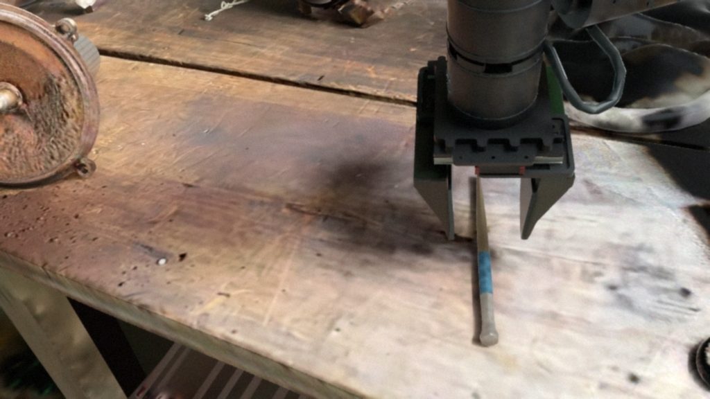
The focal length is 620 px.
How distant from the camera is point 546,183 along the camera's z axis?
39.9 centimetres

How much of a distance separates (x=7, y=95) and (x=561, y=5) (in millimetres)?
508

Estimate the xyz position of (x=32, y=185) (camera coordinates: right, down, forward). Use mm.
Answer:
(-325, -14, 625)

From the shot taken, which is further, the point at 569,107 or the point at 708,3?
the point at 708,3

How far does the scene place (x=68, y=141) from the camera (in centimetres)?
61.0

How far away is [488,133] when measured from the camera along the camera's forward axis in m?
0.392

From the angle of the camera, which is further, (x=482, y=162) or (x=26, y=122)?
(x=26, y=122)

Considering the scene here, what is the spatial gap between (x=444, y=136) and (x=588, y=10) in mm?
111

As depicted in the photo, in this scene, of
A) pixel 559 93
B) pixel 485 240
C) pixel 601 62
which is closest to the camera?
pixel 559 93

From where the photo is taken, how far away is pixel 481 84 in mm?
364

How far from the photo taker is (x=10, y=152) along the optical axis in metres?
0.612

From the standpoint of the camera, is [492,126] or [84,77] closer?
[492,126]

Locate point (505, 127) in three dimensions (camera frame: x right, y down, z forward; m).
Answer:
(0.095, -0.046, 0.391)

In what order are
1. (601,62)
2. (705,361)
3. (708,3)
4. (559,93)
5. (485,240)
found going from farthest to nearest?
(708,3) → (601,62) → (485,240) → (559,93) → (705,361)

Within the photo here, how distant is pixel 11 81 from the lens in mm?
595

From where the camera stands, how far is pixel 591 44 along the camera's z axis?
2.205ft

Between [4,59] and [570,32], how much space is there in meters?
0.599

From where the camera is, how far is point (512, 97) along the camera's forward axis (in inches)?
14.59

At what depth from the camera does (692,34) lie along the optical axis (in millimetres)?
675

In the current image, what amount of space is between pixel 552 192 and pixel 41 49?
471 millimetres

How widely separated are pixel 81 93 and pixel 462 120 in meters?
0.382

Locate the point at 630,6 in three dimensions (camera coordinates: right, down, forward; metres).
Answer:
(0.149, -0.105, 0.336)
